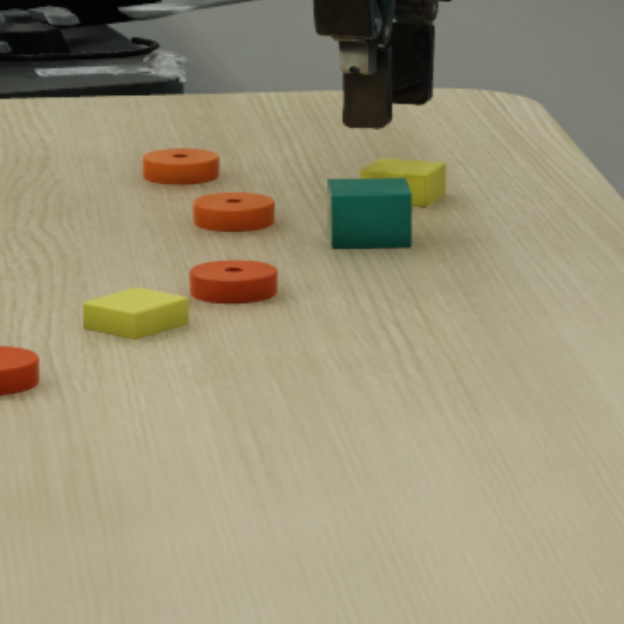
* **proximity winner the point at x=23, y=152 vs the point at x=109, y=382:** point at x=109, y=382
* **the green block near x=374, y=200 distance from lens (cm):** 161
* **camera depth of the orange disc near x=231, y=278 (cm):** 153
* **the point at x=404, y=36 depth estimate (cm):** 172
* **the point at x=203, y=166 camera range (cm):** 175
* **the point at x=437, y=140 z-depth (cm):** 184
